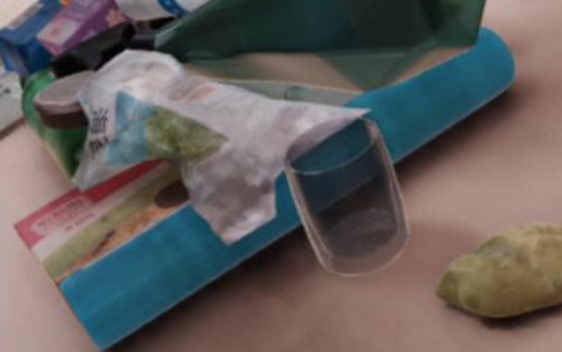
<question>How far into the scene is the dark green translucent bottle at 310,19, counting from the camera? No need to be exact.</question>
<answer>0.48 m.</answer>
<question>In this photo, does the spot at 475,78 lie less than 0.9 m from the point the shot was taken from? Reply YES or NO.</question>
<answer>YES.</answer>
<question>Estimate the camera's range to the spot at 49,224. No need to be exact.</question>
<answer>0.55 m.</answer>
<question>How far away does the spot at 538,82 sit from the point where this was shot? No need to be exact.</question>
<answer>0.54 m.</answer>
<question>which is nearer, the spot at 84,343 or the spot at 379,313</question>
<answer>The spot at 379,313.</answer>
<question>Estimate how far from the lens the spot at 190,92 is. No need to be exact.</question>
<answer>0.54 m.</answer>
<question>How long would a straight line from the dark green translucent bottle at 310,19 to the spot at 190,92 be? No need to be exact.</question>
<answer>0.10 m.</answer>
